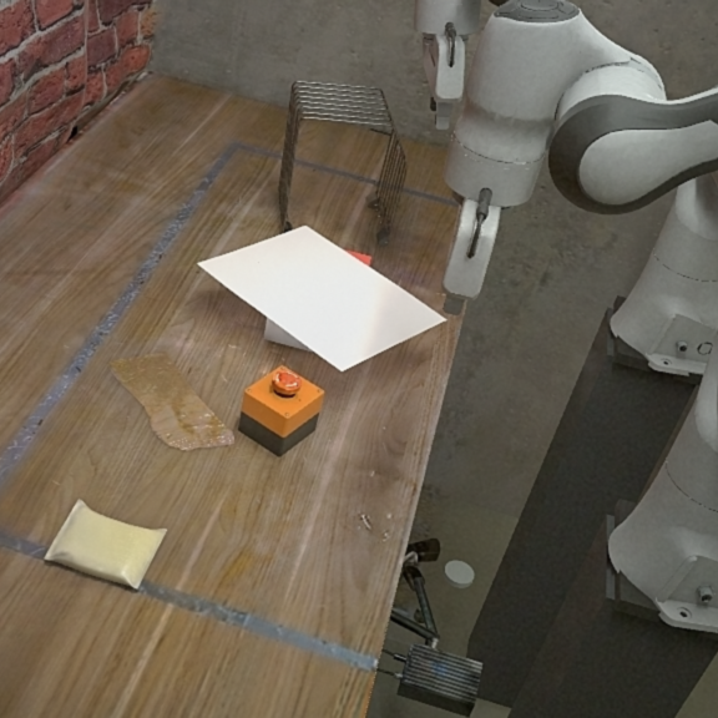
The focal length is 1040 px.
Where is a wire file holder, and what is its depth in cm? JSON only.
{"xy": [289, 152], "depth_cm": 166.3}
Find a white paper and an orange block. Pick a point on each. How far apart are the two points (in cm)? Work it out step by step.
White paper: pixel (325, 296), depth ≈ 141.6 cm
Orange block: pixel (286, 394), depth ≈ 125.3 cm
Offset across the image ≈ 13.9 cm
Depth offset = 141.6 - 125.3 = 16.3 cm
Distance = sqrt(offset across the image^2 + depth offset^2) = sqrt(13.9^2 + 16.3^2) = 21.4 cm
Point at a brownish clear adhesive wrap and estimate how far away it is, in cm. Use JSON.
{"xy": [162, 385], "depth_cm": 133.6}
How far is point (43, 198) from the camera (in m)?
1.657
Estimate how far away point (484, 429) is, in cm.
240.9
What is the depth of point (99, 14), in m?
1.896
